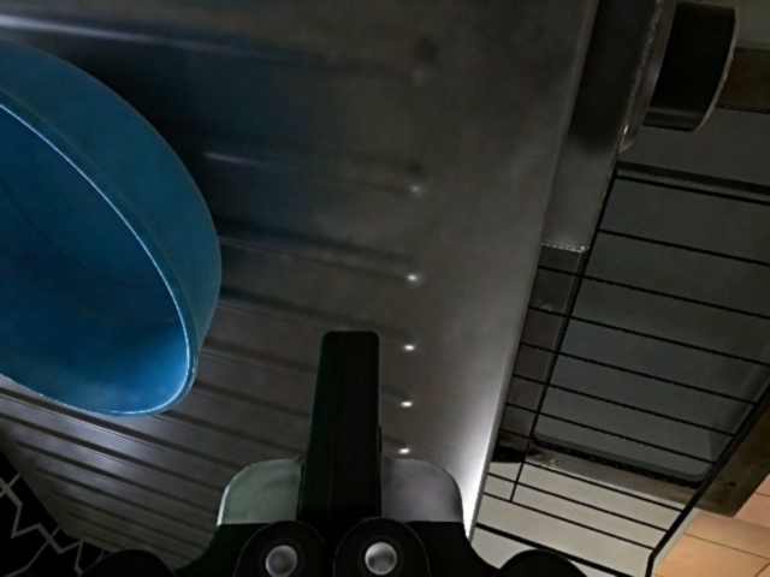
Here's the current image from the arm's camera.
Do you need to move left to be aligned with the spot at pixel (408, 299)? Reply YES or NO. NO.
How far should I advance the hand so its fingertips are level with the spot at pixel (545, 15), in cm? Digits only. 3.6
Is the gap between the fingertips and the spot at pixel (143, 473) smaller than 10 centimeters? Reply YES or NO. NO.
How far is the spot at pixel (545, 15) laterally from where the fingertips are, in cm? Digits only. Positive means right. 3.6
